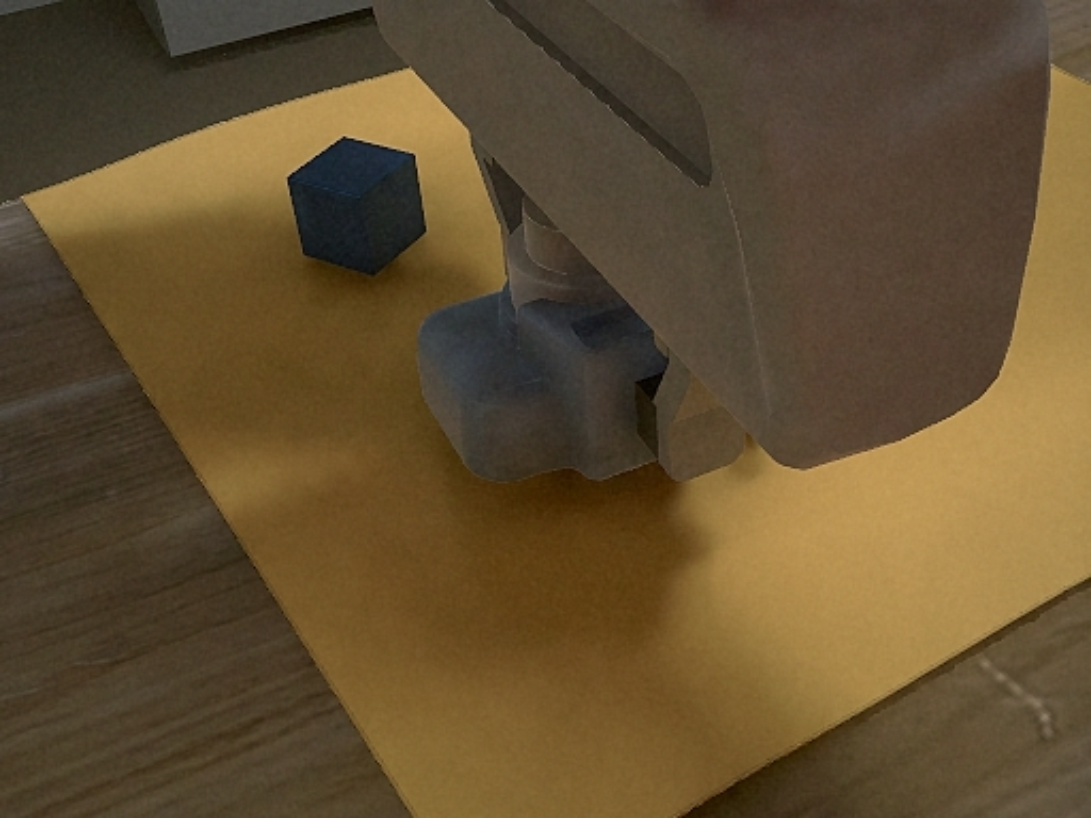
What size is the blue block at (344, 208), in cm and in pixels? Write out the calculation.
Actual size ≈ 3.5 cm
Opposite edges: (296, 218), (421, 193)
Size in pixels = sqrt((421 - 296)^2 + (218 - 193)^2) = 127 px
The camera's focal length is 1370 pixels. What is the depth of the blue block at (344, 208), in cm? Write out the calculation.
Distance = focal length * actual size / size in pixels = 1370 * 3.5 / 127 = 37.8 cm
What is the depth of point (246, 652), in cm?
27.7
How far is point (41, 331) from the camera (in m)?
0.373
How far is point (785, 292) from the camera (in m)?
0.182
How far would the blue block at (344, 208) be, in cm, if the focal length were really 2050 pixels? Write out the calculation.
Distance = focal length * actual size / size in pixels = 2050 * 3.5 / 127 = 56.5 cm
